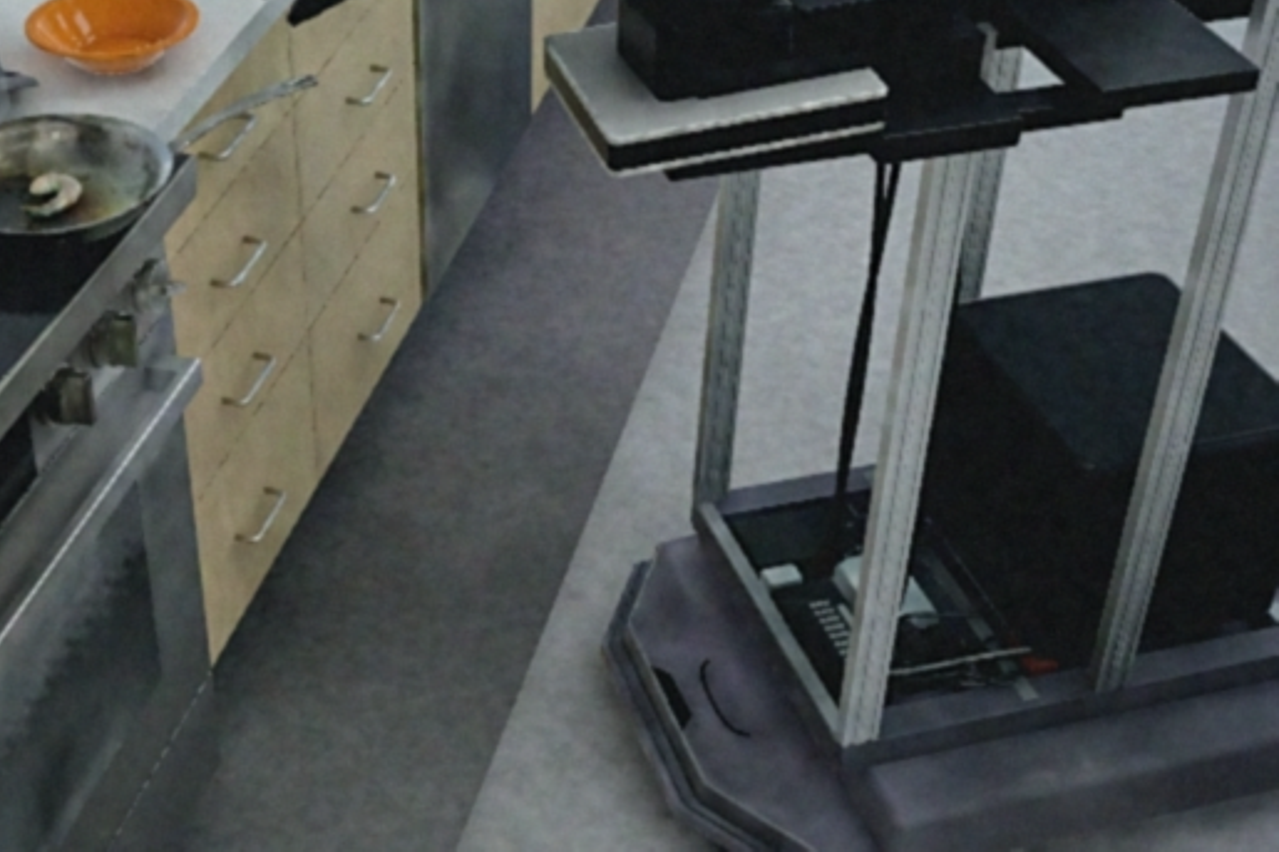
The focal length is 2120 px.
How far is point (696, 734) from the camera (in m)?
2.387
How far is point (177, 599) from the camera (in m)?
2.184
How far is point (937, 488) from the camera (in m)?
2.480
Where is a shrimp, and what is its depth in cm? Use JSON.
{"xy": [65, 197], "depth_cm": 185.1}
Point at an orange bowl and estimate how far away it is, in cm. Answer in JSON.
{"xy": [75, 21], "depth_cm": 213.9}
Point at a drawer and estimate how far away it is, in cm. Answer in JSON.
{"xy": [209, 430], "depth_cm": 233.1}
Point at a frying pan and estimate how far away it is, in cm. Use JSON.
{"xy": [117, 192], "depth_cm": 187.9}
